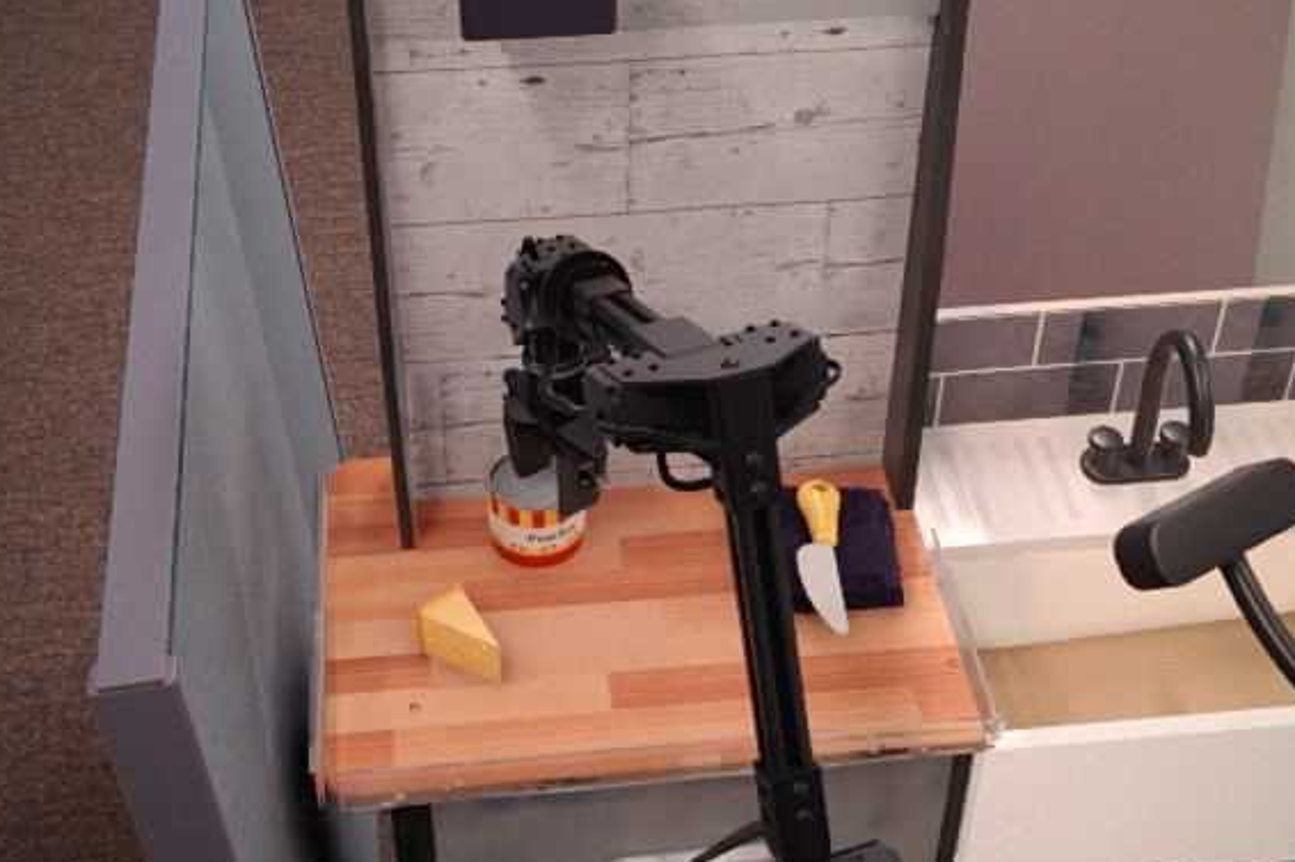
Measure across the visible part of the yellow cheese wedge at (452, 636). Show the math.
Physical size ≈ 5.7 cm
Endpoints: (428, 599), (478, 676)
Size in the image = √((478 − 428)² + (676 − 599)²) = 92 px
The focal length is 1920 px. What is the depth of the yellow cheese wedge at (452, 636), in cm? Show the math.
Depth = focal length × physical size ÷ size in the image = 1920 × 5.7 ÷ 92 = 119.0 cm
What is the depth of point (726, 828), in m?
1.198
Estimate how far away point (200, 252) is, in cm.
112.5
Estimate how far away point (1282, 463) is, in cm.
77.7
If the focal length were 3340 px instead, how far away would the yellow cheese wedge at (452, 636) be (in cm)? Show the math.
Depth = focal length × physical size ÷ size in the image = 3340 × 5.7 ÷ 92 = 206.9 cm
